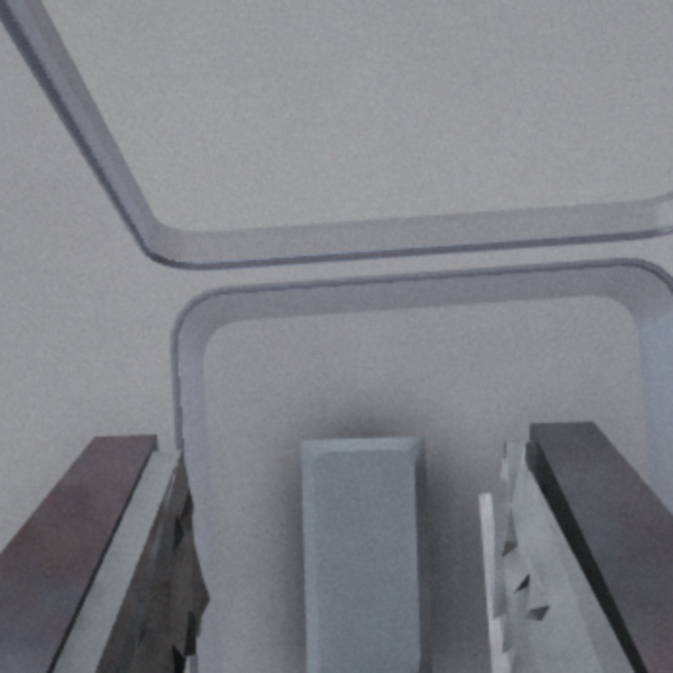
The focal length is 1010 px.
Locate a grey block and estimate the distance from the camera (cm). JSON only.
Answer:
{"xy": [348, 516], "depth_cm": 11.1}

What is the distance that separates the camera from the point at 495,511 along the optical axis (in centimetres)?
6.9

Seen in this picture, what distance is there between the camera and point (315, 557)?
111 mm

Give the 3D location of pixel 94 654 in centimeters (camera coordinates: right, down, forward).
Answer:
(-1.1, 1.5, 4.5)

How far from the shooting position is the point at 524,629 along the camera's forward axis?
0.200 feet

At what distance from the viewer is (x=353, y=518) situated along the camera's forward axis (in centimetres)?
11.1

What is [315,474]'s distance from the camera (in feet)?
0.37

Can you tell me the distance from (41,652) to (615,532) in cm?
3.0

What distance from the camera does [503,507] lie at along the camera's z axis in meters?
0.07

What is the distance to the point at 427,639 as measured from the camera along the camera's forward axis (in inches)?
4.33

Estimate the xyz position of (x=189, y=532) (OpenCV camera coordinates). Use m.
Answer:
(-0.010, 0.014, 0.069)

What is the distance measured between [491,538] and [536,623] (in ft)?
0.19

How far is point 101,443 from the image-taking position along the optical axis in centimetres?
7.0
